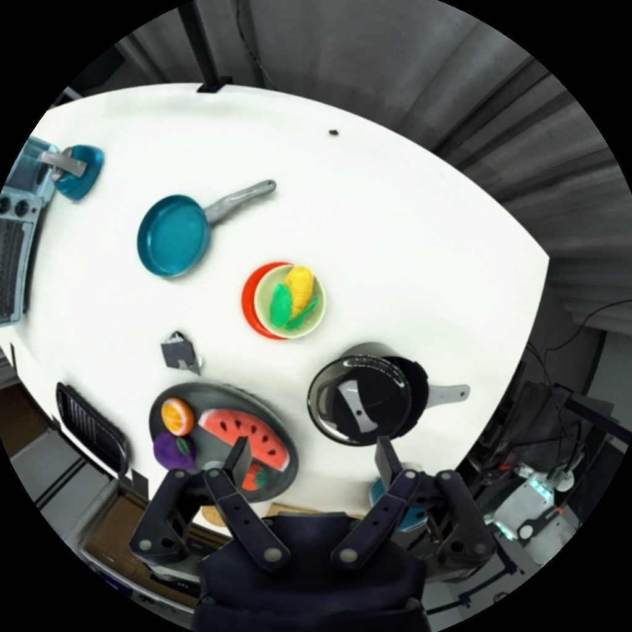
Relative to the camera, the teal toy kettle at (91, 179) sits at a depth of 0.23m.
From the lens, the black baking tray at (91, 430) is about 0.32m away.
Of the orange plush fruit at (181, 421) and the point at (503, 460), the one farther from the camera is the point at (503, 460).
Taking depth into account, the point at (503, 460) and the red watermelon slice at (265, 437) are 0.49m apart.
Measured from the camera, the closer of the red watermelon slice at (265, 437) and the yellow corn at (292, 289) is the yellow corn.
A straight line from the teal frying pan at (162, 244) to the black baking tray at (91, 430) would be 0.48m long.
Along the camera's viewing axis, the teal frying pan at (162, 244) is 0.27m out.
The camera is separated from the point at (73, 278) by 0.27m.
